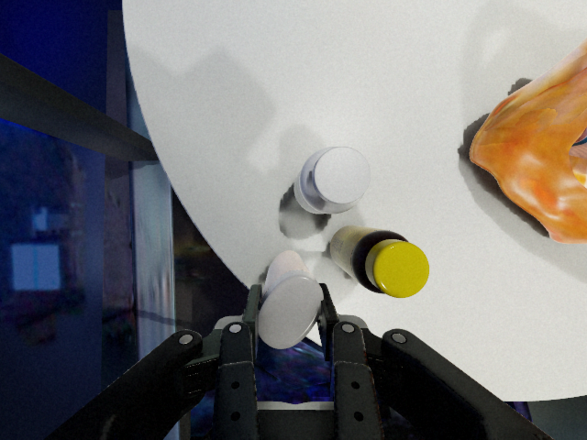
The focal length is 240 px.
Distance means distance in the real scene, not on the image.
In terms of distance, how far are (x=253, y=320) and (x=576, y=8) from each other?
476 millimetres

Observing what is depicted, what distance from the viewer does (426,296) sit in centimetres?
28.6

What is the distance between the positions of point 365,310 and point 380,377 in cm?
19.6

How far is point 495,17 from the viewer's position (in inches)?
11.16

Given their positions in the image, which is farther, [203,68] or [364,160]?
[203,68]

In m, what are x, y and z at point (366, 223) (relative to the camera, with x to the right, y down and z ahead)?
(0.081, 0.003, 0.278)

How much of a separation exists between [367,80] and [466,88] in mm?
113

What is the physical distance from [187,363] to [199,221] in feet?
0.636

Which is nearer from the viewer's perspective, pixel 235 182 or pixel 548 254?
pixel 235 182

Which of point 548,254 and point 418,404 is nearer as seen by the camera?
point 418,404

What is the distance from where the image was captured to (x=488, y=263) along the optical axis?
0.291 meters

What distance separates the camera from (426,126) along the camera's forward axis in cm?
28.1

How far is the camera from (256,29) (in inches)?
10.37

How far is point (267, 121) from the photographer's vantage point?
0.267 meters

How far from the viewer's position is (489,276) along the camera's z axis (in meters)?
0.291

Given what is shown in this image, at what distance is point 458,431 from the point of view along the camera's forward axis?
0.270 ft

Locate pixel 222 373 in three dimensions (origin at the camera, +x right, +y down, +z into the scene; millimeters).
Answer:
(-22, 48, 74)
